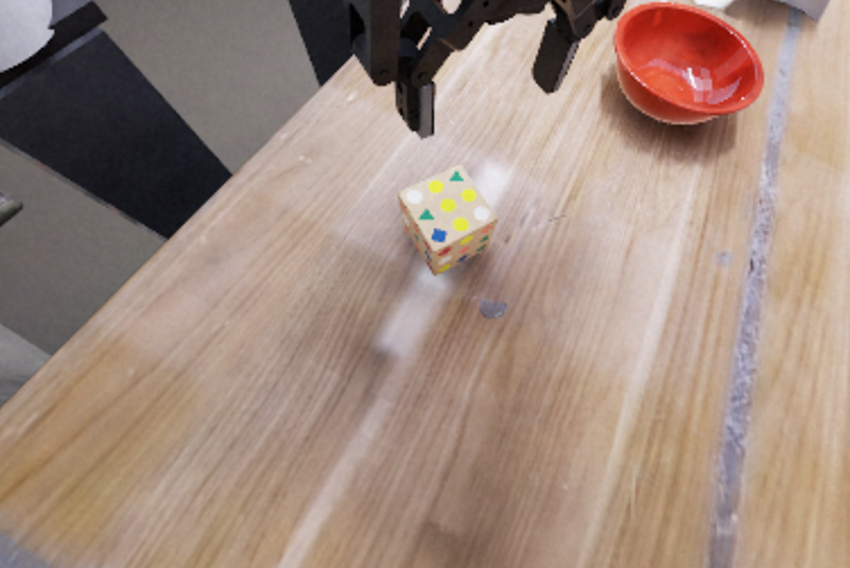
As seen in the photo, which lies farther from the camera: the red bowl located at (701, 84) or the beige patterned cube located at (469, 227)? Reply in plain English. The red bowl is further away.
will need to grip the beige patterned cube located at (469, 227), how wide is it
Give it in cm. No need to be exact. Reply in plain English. Around 7 centimeters, I'd say.
